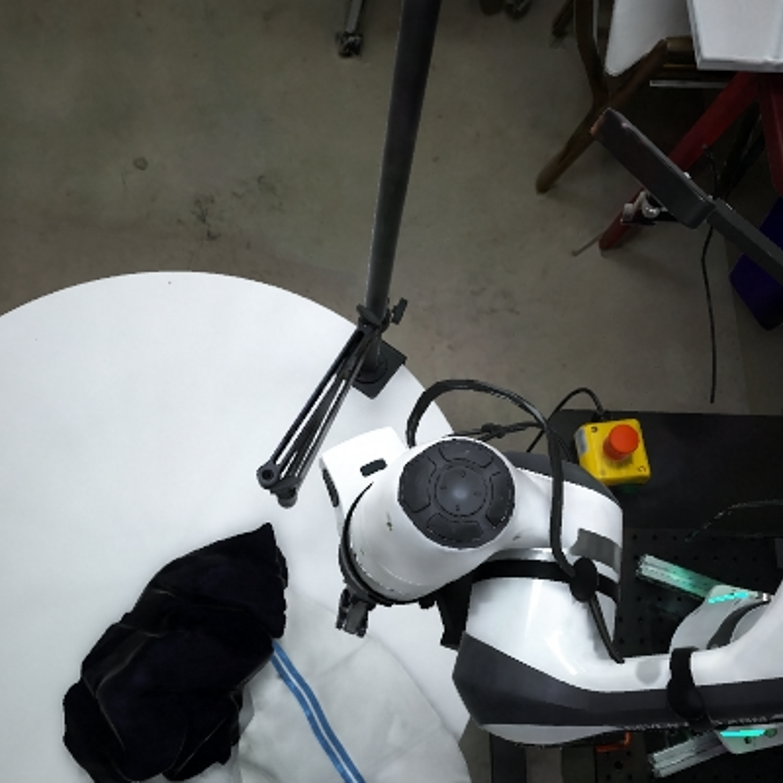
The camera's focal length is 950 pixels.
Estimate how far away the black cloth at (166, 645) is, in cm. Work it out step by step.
Physical size: about 18.4 cm
Opposite edges: (119, 621), (246, 685)
Size in the image = sqrt((246 - 119)^2 + (685 - 621)^2) = 142 px
Distance from the camera = focal length * physical size / size in the image = 950 * 18.4 / 142 = 123.1 cm
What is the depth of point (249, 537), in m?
1.264
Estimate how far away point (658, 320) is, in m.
2.242
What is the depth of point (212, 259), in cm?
219.4
